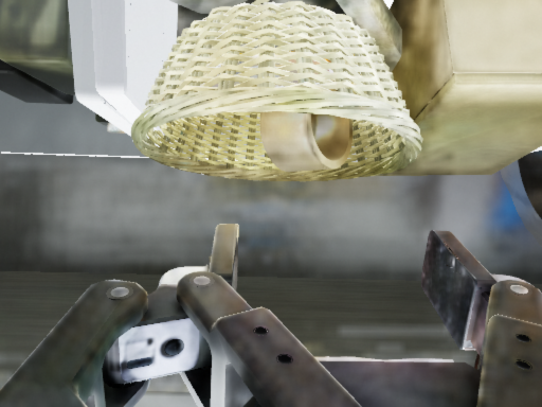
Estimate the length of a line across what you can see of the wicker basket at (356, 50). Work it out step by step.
Actual size ≈ 12.6 cm
Edges: (150, 90), (399, 90)
Size in the image = 399 - 150 = 249 px
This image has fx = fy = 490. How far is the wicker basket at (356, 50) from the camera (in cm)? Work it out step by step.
Distance from the camera = focal length * actual size / size in the image = 490 * 12.6 / 249 = 24.8 cm
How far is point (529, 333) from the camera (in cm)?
9.5
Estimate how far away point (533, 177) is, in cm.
44.2
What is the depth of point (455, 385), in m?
0.090
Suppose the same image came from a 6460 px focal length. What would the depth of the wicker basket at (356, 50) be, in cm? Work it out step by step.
Distance from the camera = focal length * actual size / size in the image = 6460 * 12.6 / 249 = 326.9 cm
